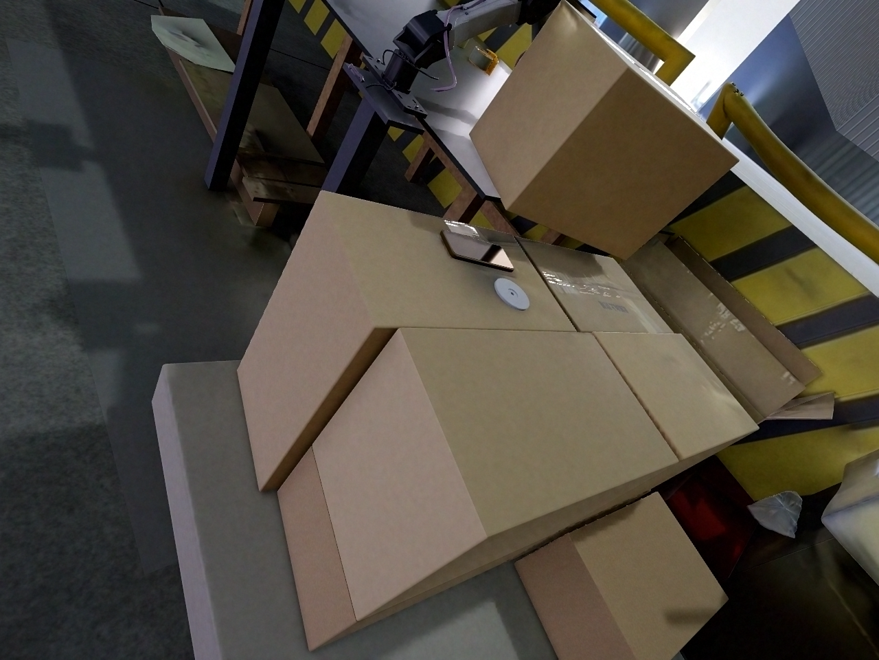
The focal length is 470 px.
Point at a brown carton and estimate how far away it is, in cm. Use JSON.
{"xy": [564, 430], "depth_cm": 69.3}
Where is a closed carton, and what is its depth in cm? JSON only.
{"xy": [628, 165], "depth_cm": 98.4}
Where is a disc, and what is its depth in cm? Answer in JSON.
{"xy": [521, 300], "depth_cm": 89.5}
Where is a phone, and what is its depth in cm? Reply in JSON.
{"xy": [466, 245], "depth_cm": 91.3}
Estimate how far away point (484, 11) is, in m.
0.98
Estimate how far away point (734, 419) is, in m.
1.07
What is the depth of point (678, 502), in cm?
141.7
